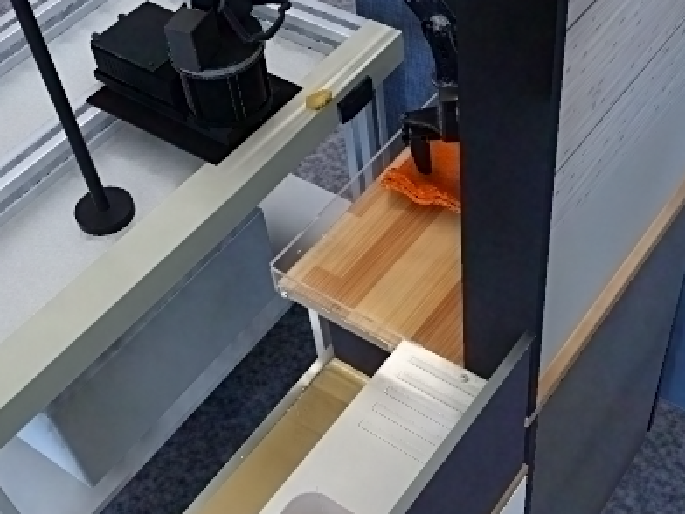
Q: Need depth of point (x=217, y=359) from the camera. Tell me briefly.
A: In camera coordinates, point (x=217, y=359) has a depth of 1276 millimetres.
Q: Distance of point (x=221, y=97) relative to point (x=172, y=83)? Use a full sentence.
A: The real-world distance between point (x=172, y=83) and point (x=221, y=97) is approximately 58 millimetres.
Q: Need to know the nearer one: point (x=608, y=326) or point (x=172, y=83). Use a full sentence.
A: In this photo, of point (x=608, y=326) and point (x=172, y=83), the one closer to the camera is point (x=608, y=326).
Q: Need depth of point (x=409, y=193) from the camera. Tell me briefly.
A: Point (x=409, y=193) appears at a camera distance of 934 millimetres.
